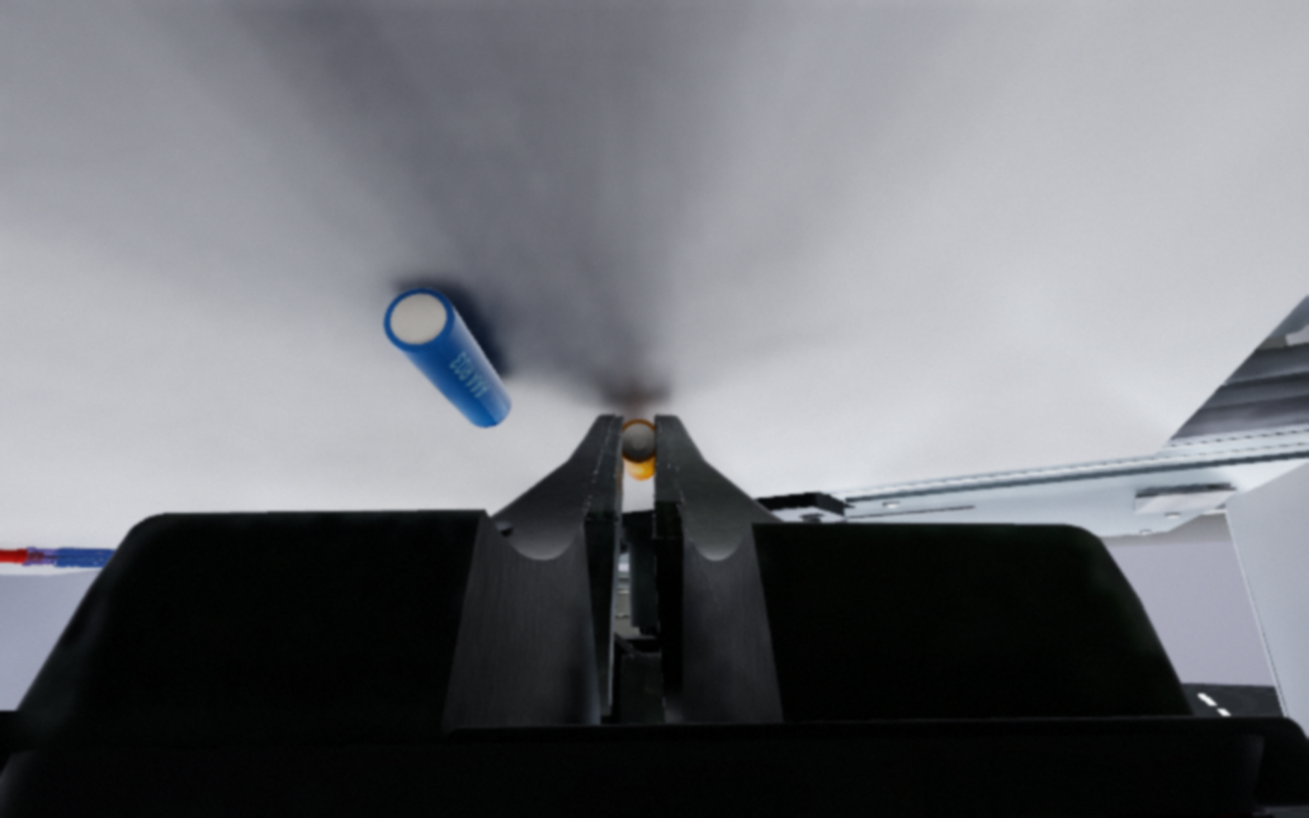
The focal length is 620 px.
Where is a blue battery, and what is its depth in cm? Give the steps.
Location: (452, 357)
Endpoints: (428, 379), (471, 337)
Size in pixels = sqrt((471 - 428)^2 + (379 - 337)^2) = 60 px
True size: about 1.0 cm
Distance = focal length * true size / size in pixels = 620 * 1.0 / 60 = 10.3 cm
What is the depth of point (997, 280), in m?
0.10
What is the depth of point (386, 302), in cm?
9.7
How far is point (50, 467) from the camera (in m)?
0.20
